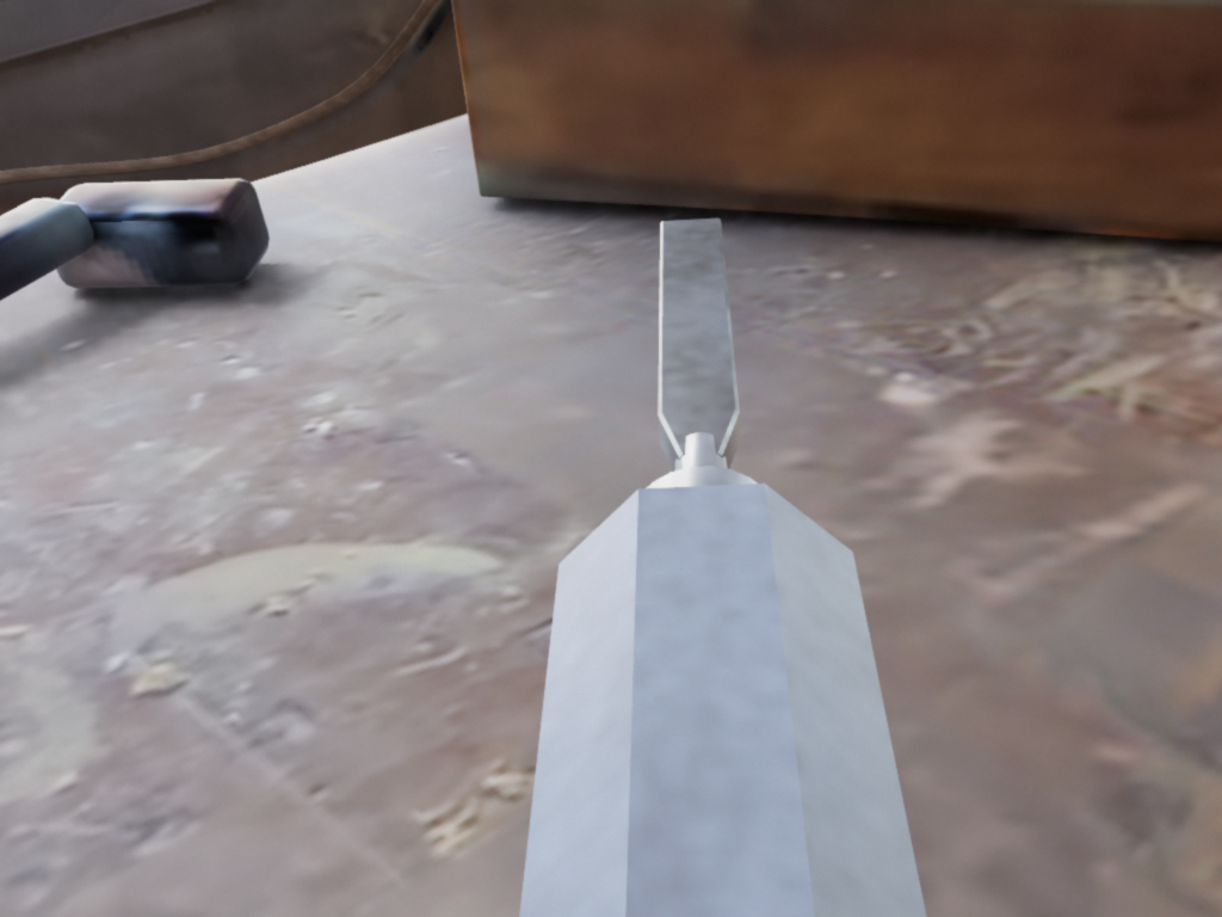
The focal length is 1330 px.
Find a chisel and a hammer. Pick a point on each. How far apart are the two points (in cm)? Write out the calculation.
Chisel: pixel (761, 752), depth ≈ 9.7 cm
Hammer: pixel (105, 252), depth ≈ 38.9 cm
Gap across the image ≈ 17.9 cm
Depth gap = 38.9 − 9.7 = 29.2 cm
Straight-line distance = √(gap across the image² + depth gap²) = √(17.9² + 29.2²) = 34.2 cm
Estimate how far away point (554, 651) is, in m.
0.120
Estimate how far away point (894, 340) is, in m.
0.327
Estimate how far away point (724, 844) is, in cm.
9.0
